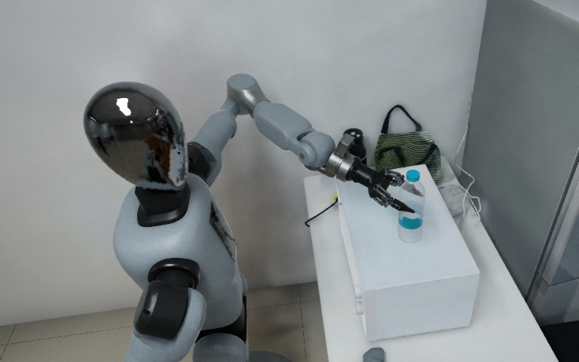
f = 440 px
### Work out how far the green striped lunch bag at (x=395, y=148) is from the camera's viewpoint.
1.66 meters.

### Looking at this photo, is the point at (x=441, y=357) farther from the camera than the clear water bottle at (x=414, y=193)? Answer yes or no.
Yes.

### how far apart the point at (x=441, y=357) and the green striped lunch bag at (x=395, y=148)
0.74 meters.

